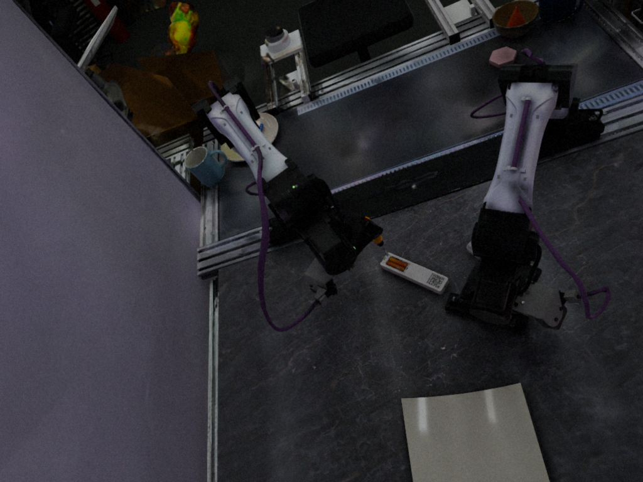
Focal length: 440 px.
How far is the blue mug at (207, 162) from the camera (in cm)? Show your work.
Real size: about 11.9 cm
Opposite edges: (193, 148), (222, 177)
Size in pixels = sqrt((222 - 193)^2 + (177 - 148)^2) = 41 px
Distance = focal length * real size / size in pixels = 440 * 11.9 / 41 = 127.7 cm
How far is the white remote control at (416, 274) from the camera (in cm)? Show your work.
Real size: about 15.2 cm
Opposite edges: (382, 259), (446, 287)
Size in pixels = sqrt((446 - 382)^2 + (287 - 259)^2) = 70 px
Distance = focal length * real size / size in pixels = 440 * 15.2 / 70 = 95.5 cm
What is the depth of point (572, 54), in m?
1.121
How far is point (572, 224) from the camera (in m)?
0.897
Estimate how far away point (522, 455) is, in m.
0.712
